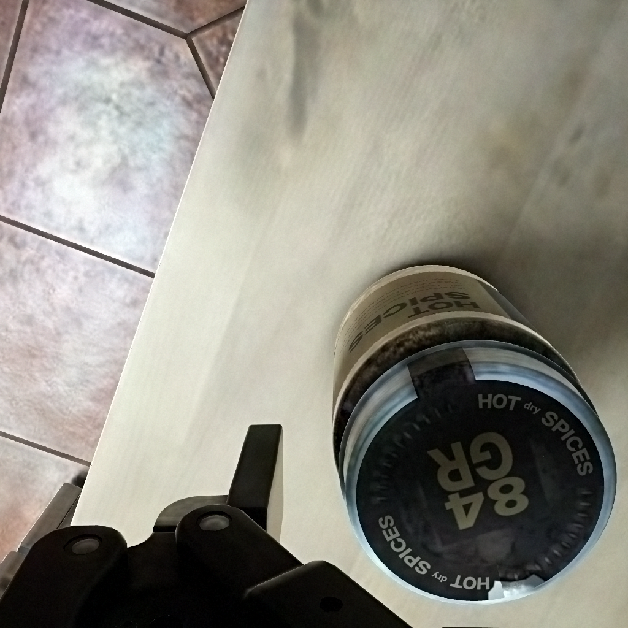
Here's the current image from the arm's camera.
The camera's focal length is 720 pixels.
I want to know how far pixel (282, 15) is from the camera.
20 centimeters

the depth at pixel (587, 406)?
13 centimeters

What's the depth to pixel (278, 196)?
21 centimeters

Measure how far pixel (282, 15) and pixel (315, 84) are from each other.
2 centimeters

Tell me the distance from the camera to pixel (116, 373).
121 centimeters

